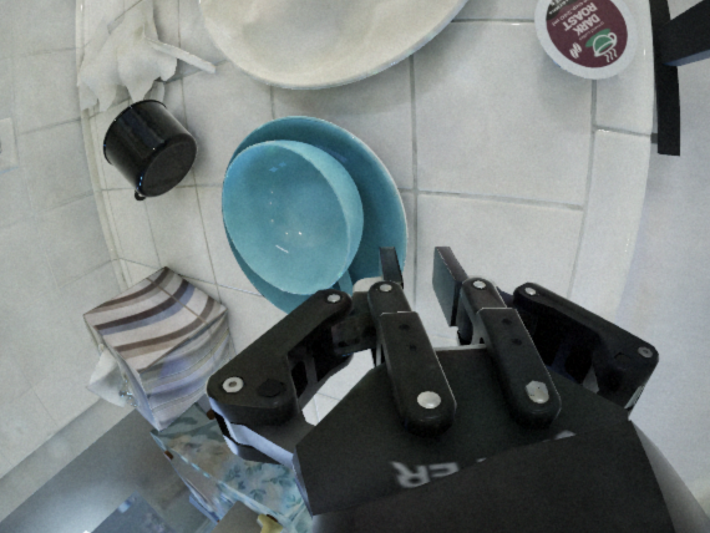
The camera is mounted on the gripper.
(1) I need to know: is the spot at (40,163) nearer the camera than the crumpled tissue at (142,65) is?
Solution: No
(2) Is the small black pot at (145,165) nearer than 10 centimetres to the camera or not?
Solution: No
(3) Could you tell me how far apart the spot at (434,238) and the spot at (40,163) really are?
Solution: Looks like 50.8 centimetres.
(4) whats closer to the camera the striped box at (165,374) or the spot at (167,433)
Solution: The striped box at (165,374) is nearer the lens.
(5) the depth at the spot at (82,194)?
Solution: The spot at (82,194) sits about 40.5 centimetres away.
